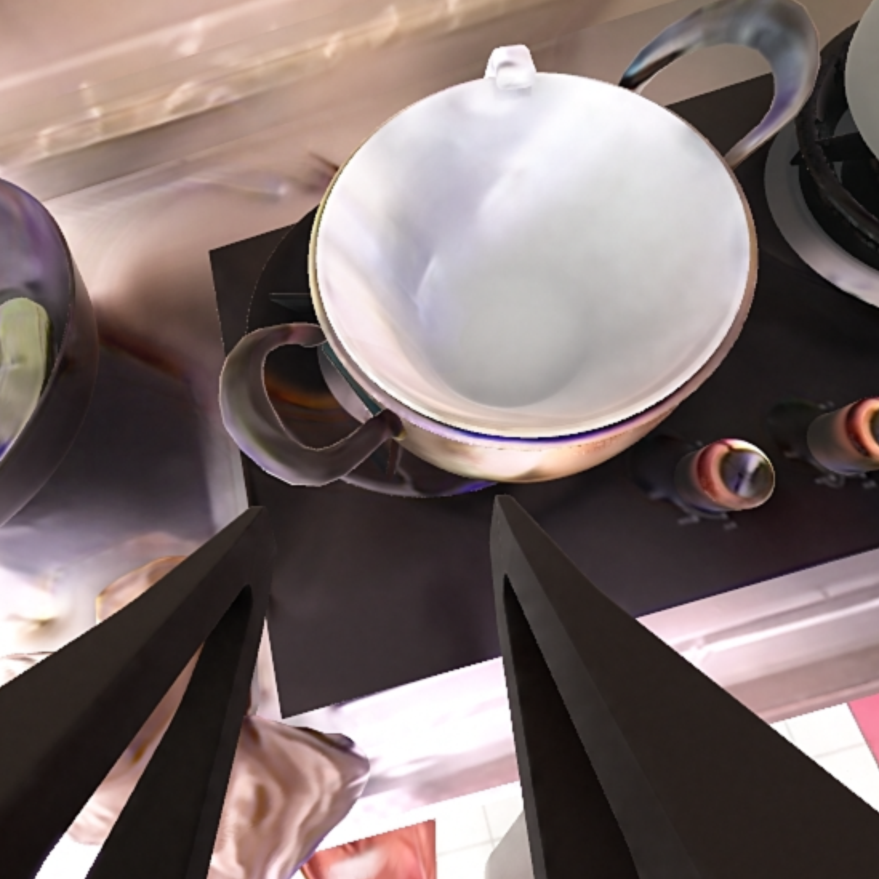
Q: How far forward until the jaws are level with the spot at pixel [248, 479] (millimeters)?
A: 193
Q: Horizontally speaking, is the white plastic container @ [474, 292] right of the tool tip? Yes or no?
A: Yes.
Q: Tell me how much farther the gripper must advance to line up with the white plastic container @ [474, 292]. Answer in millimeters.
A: 212
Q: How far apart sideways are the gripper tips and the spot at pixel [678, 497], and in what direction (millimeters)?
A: right: 184
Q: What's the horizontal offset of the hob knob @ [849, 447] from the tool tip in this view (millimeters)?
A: right: 269
